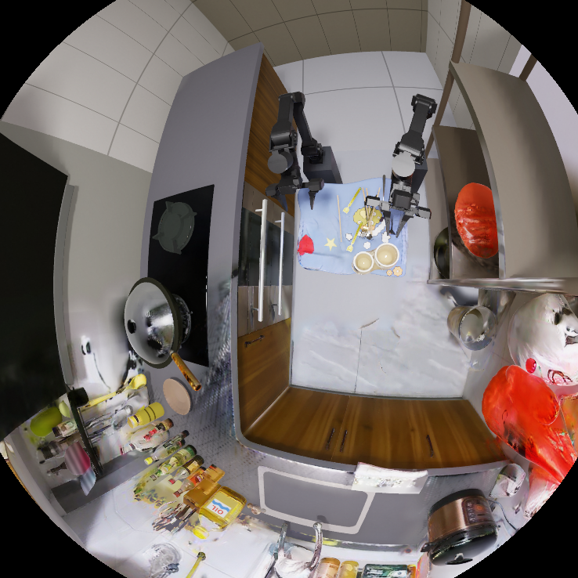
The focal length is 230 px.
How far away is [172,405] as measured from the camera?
0.917 m

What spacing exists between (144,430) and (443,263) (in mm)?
1824

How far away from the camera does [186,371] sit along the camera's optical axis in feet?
2.168

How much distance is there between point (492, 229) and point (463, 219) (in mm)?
149

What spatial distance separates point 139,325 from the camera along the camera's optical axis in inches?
27.48

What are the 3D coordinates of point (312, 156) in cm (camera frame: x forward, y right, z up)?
(92.6, 10.8, 60.3)

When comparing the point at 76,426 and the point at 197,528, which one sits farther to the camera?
the point at 197,528

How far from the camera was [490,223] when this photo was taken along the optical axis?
2.265 feet

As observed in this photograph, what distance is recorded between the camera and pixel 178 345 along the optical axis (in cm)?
74.0

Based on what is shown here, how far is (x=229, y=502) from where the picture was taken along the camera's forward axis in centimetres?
77.0

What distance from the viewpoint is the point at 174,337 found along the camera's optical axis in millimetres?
724

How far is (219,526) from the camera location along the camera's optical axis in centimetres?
61.9

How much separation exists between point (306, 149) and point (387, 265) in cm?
58.4

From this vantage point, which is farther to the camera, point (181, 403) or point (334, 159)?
point (334, 159)

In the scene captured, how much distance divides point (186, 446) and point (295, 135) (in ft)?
4.619

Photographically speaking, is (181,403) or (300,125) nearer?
(300,125)

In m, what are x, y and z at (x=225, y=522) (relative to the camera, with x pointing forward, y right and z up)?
(0.648, -0.294, -1.080)
